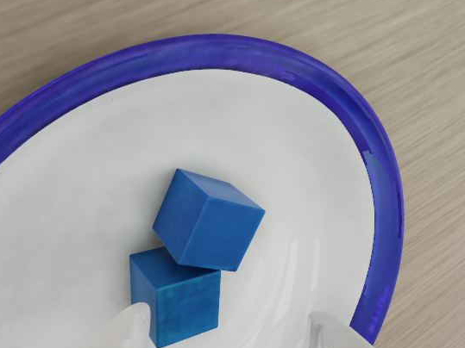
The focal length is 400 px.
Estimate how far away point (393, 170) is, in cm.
11.4
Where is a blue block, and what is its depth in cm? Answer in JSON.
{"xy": [210, 211], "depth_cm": 9.8}
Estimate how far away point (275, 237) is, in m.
0.138
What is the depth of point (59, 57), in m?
0.099
